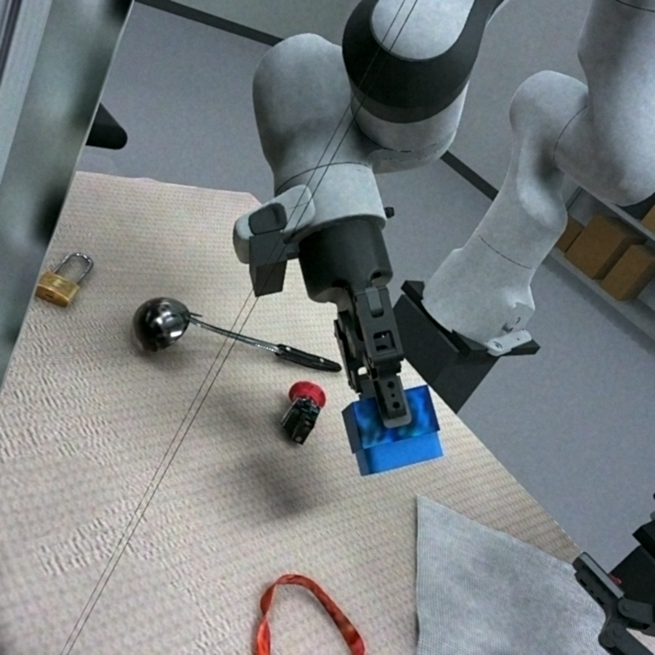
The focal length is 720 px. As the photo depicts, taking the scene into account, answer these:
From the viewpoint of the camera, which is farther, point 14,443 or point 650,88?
point 650,88

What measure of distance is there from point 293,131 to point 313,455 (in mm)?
322

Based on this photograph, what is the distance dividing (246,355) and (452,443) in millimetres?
274

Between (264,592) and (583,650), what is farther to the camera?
(583,650)

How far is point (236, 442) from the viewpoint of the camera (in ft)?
2.257

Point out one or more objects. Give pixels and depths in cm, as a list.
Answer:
- silver ladle [161, 321]: 71.7 cm
- blue box [386, 446]: 54.6 cm
- orange lanyard [331, 609]: 57.2 cm
- brass padlock [63, 293]: 71.8 cm
- red push button switch [308, 407]: 72.6 cm

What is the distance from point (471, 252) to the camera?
1083mm

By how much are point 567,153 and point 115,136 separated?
1171 millimetres

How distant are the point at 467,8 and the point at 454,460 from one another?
50.9cm

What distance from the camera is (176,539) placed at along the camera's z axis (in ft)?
1.853

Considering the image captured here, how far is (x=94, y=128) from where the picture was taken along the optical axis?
170.9 centimetres

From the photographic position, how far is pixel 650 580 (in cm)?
87.7

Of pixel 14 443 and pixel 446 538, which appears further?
pixel 446 538

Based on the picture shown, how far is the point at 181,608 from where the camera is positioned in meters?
0.519

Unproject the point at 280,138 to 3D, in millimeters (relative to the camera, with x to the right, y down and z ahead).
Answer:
(-39, -158, 597)

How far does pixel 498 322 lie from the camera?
1092mm

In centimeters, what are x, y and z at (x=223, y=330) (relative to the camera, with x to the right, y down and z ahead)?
(-11.3, 0.3, 78.1)

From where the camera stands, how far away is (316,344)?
90.5 cm
